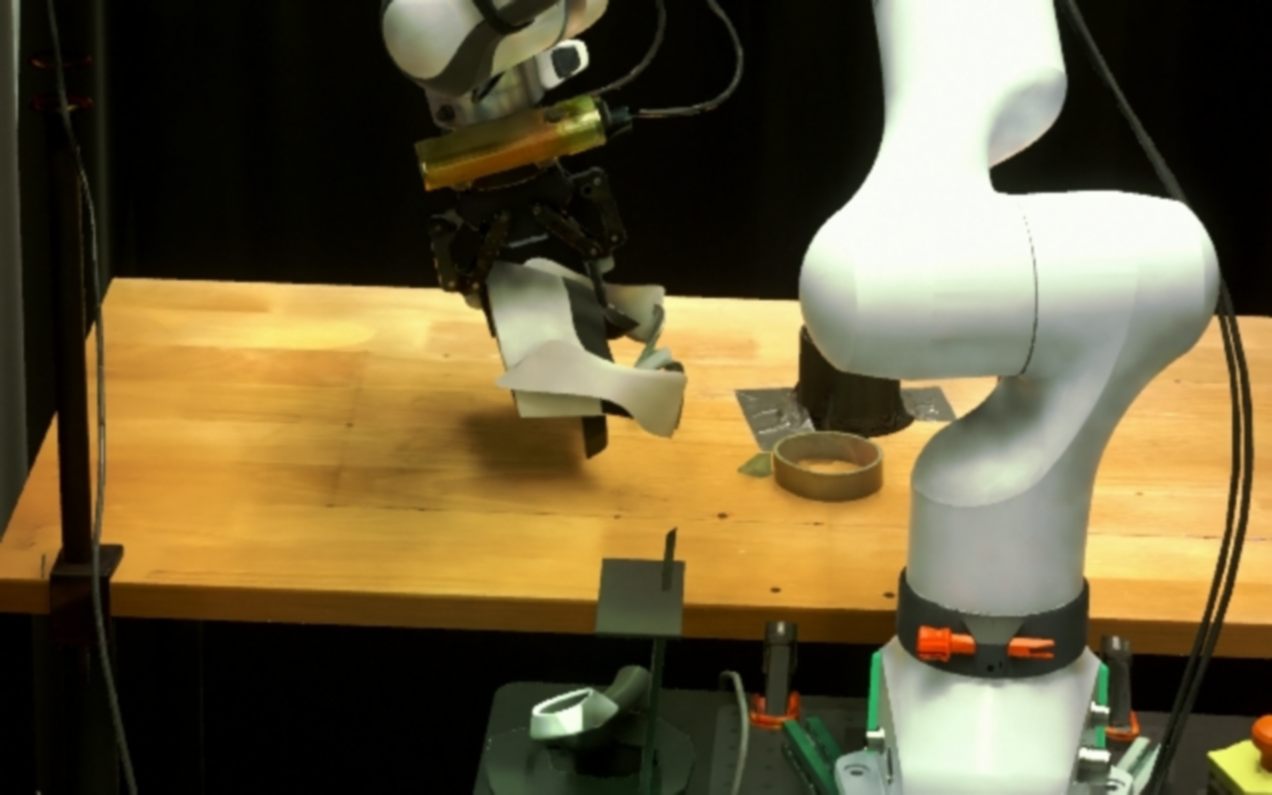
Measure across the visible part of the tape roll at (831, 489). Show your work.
Actual size ≈ 10.9 cm
Edge pixels: (741, 467), (884, 467)
Apparent size = 884 − 741 = 143 px
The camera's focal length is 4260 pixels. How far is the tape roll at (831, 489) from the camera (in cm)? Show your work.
Depth = focal length × actual size / apparent size = 4260 × 10.9 / 143 = 324.7 cm
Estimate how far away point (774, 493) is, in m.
3.185
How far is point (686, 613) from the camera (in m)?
3.009
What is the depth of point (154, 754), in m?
4.025
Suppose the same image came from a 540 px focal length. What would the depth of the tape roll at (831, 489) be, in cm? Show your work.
Depth = focal length × actual size / apparent size = 540 × 10.9 / 143 = 41.2 cm
